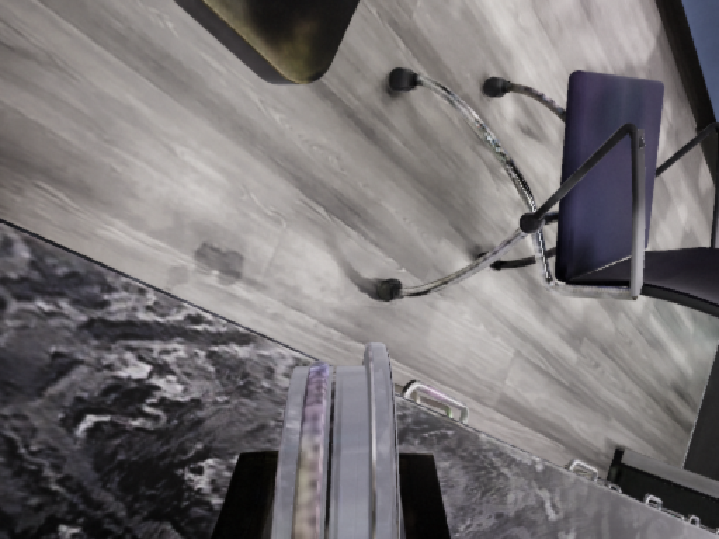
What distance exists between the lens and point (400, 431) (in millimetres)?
284

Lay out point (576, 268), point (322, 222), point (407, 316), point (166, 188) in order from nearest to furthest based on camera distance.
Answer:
1. point (166, 188)
2. point (576, 268)
3. point (322, 222)
4. point (407, 316)

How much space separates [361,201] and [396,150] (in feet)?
0.563

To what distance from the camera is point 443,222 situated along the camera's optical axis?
5.978 ft

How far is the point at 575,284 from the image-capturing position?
4.326ft

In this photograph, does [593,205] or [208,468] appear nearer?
[208,468]

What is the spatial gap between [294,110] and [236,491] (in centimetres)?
130.1

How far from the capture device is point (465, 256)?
1941 mm

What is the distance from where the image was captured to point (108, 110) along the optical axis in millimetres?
1056

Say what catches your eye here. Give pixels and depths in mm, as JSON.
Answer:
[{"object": "drawer handle", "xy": [444, 397], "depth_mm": 549}, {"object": "chair", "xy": [598, 117], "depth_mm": 1307}, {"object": "clear round container", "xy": [346, 468], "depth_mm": 98}]

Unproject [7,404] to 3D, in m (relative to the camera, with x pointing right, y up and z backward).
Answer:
(-0.085, -0.033, -0.156)

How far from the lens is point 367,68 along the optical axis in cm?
148.7

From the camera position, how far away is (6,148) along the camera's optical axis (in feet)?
3.123

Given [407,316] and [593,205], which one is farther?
[407,316]

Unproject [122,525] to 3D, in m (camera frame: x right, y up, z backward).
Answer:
(-0.068, -0.074, -0.187)

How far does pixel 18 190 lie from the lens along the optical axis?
97.5 cm

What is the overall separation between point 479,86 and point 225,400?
1768mm

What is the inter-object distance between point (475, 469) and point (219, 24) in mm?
248
